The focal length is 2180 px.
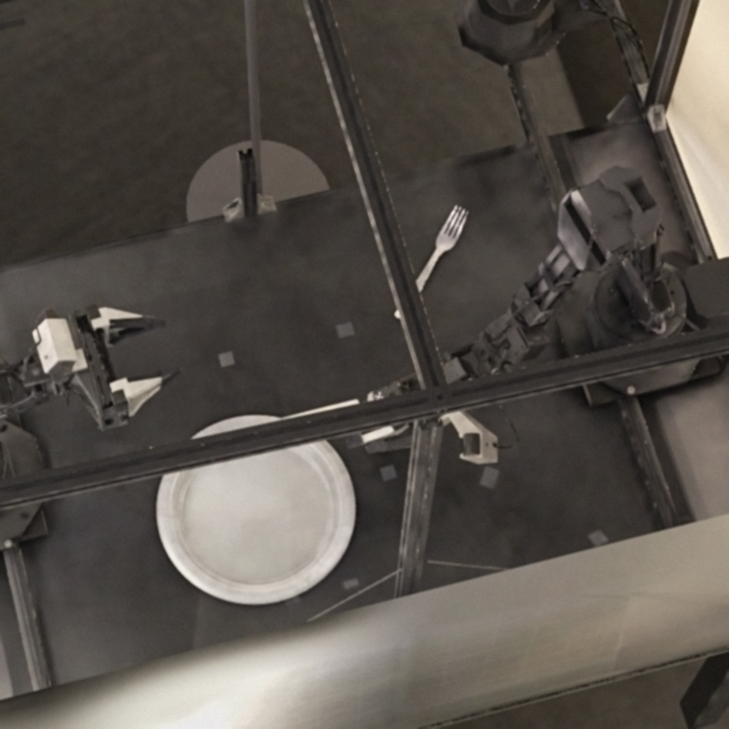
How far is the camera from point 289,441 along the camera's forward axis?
1831mm

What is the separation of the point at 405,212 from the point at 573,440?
412 millimetres

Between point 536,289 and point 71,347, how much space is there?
0.58 meters

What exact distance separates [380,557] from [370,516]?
0.191 ft

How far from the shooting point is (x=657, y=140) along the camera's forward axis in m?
3.11

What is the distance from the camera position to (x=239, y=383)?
9.753 feet

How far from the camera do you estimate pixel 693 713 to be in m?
3.49

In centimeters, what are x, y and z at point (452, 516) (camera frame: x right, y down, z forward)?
(11.7, 20.3, 290.4)

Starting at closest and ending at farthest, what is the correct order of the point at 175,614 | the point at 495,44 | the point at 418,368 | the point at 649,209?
the point at 418,368 → the point at 649,209 → the point at 175,614 → the point at 495,44

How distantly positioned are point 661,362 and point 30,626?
1.21 meters

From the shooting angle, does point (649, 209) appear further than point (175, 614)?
No

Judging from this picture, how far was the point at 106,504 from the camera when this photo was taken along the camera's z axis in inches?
114.16

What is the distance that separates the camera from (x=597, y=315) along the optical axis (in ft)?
9.54

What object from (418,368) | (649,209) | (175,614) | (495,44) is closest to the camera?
(418,368)

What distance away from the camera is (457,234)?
306.2 cm

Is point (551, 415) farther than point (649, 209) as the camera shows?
Yes

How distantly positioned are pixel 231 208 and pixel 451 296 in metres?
0.34

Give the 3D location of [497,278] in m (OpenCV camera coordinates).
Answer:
(0.186, -0.120, 3.045)

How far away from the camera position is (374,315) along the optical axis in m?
3.02

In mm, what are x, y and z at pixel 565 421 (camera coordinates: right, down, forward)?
(273, 78, 2962)

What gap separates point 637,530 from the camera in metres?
2.90

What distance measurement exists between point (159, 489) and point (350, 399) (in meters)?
0.29

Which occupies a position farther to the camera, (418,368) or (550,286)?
(550,286)
